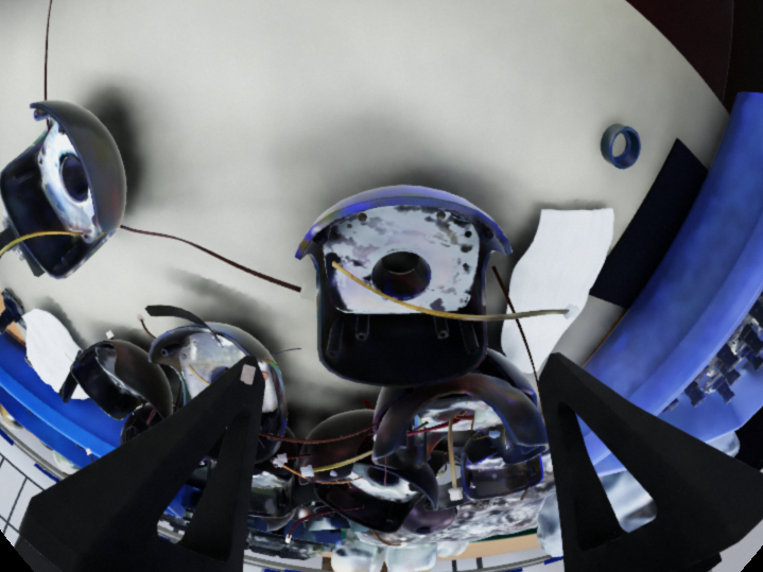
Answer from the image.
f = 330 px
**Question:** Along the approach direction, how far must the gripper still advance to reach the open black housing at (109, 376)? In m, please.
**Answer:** I'd say 0.045 m.

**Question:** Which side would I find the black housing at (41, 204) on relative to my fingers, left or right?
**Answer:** Left, no doubt.

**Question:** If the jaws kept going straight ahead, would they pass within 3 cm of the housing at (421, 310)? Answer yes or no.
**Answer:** yes

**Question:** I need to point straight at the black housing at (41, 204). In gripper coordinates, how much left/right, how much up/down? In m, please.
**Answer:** It's 0.191 m to the left and 0.047 m up.

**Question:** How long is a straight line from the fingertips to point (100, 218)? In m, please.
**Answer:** About 0.124 m.

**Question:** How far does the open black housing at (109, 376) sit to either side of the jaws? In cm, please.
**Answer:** Around 22.5 cm to the left.

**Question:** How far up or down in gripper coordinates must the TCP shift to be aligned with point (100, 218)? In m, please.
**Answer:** The TCP, moving up or down in the gripper's own frame to center on point (100, 218), needs to go 0.043 m up.

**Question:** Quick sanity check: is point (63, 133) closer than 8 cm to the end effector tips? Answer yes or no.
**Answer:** no

